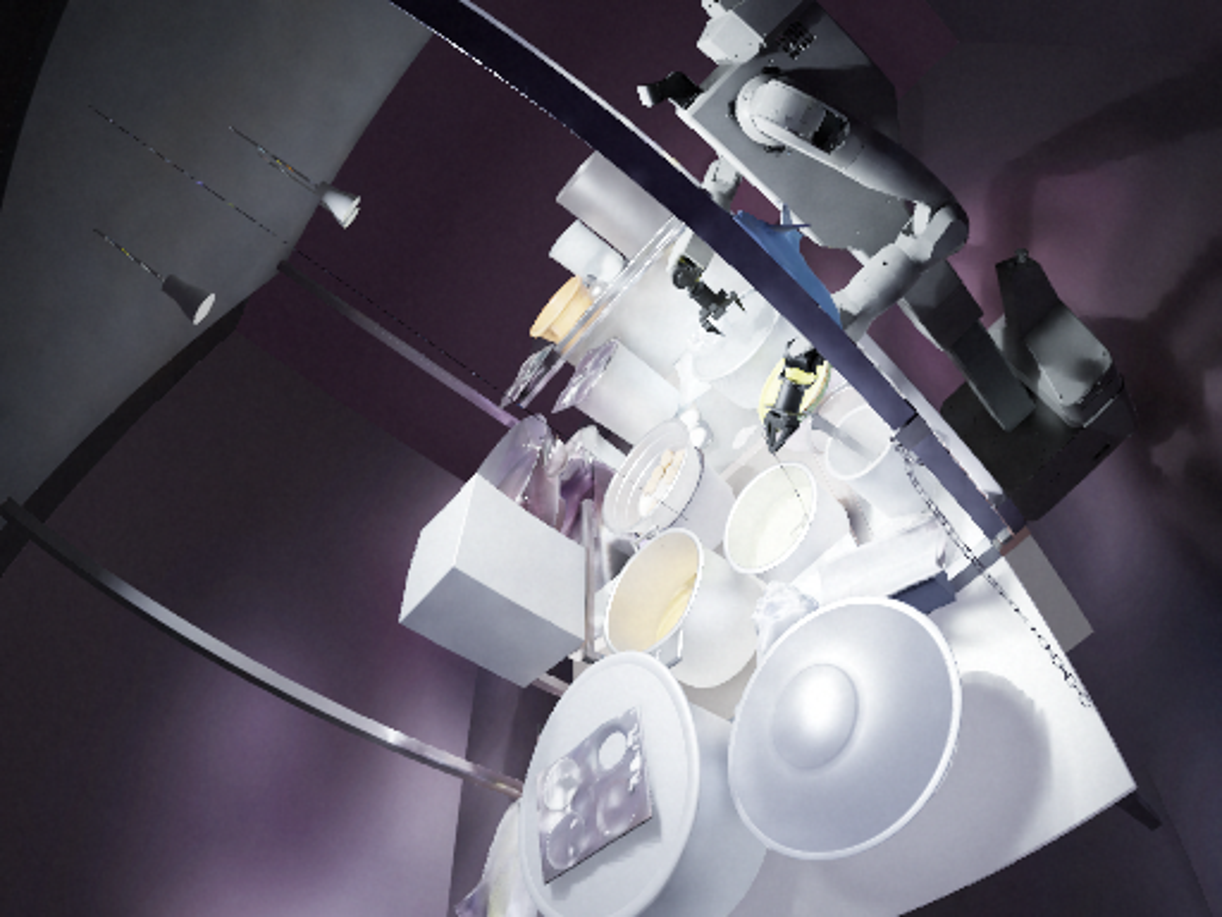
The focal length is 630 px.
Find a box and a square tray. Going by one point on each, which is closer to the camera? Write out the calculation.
Box: at (514, 581), depth ≈ 137.3 cm
Square tray: at (607, 786), depth ≈ 102.5 cm
Compare the depths: 102.5 < 137.3
Answer: square tray
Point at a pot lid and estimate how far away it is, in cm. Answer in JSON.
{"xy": [810, 724], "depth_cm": 81.9}
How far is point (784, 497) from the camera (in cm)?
144.6
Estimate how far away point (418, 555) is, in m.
1.53
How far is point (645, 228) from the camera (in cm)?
229.5
